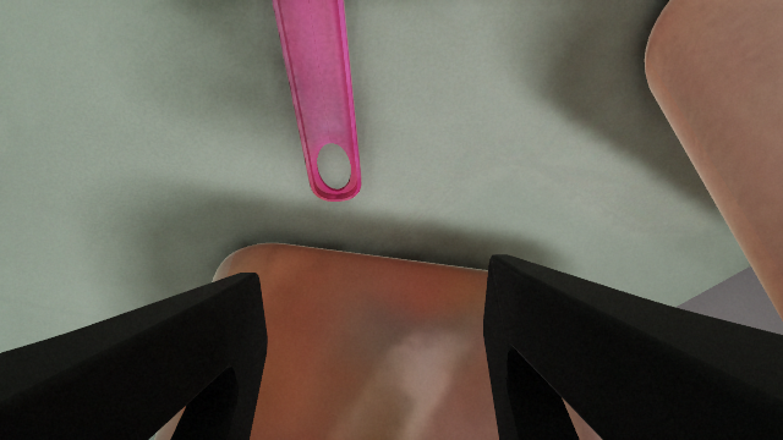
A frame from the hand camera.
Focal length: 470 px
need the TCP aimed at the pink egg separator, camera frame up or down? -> up
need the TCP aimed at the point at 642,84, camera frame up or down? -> up
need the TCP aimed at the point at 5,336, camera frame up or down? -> down
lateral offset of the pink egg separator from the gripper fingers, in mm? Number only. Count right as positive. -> -28
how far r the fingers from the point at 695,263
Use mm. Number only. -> 276
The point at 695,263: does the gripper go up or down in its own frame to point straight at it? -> down
